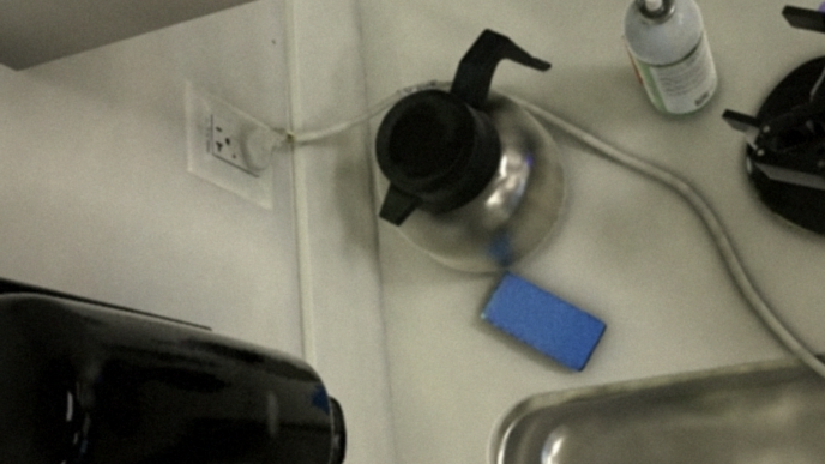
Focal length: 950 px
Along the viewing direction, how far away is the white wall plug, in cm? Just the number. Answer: 77.3
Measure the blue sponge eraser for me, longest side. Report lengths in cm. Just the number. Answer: 10.8
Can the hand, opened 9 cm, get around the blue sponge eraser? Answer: yes
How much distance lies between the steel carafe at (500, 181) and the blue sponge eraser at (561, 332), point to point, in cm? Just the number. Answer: 15.7
